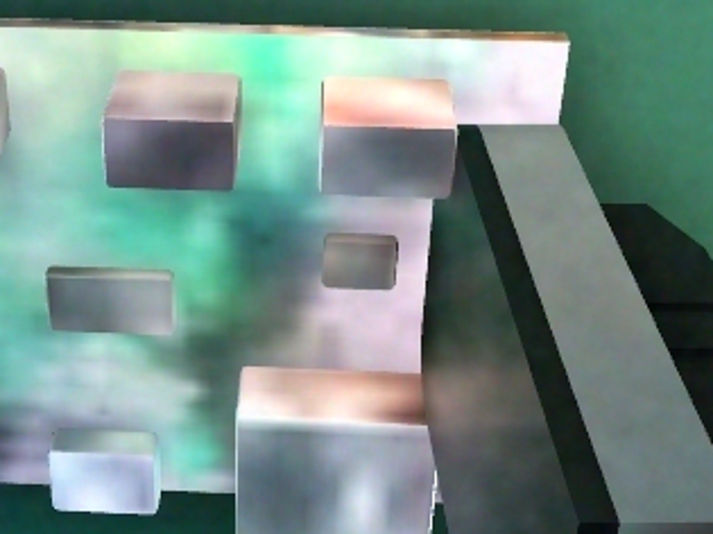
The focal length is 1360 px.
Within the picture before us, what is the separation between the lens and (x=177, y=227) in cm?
9.1

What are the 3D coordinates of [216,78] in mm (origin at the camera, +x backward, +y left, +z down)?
(-84, 9, -12)

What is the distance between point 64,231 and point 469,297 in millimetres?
30

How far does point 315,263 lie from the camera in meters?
0.093

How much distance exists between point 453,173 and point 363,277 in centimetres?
1.3

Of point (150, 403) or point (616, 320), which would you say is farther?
point (150, 403)

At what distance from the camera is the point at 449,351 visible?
84 millimetres

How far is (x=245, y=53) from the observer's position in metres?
0.084

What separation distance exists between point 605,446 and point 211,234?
0.040m

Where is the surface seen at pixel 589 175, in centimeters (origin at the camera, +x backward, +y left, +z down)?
(-10.8, -1.8, -0.7)

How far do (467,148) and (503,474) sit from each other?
21 millimetres

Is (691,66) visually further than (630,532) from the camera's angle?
Yes

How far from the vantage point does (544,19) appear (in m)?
0.103

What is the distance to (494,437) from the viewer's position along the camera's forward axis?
70mm

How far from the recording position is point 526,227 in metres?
0.072

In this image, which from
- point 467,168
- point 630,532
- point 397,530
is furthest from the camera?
point 397,530

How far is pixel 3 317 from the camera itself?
9.5 centimetres
